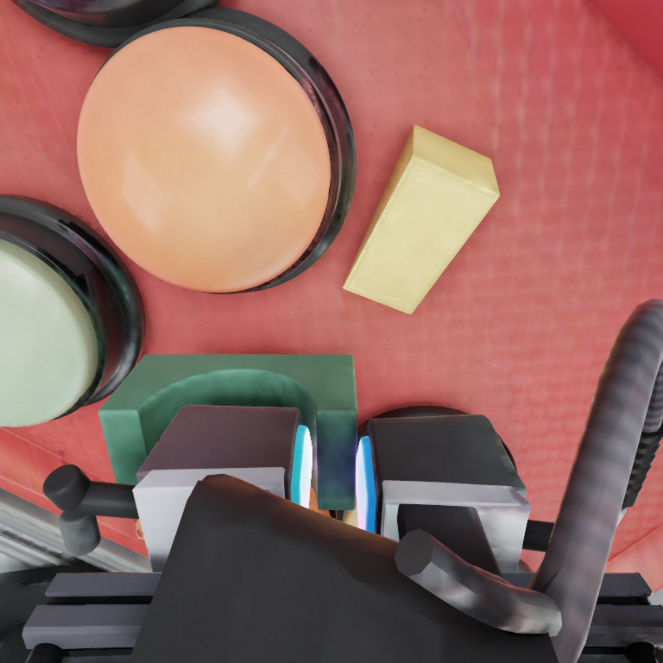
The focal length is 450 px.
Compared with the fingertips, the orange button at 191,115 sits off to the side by 1.4 inches left.
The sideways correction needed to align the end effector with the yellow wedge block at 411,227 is 1.0 inches right.
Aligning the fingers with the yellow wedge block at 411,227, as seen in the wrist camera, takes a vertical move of 1.5 inches up.
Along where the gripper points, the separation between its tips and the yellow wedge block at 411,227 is 2.3 inches.
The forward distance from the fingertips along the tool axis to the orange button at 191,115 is 1.4 inches.
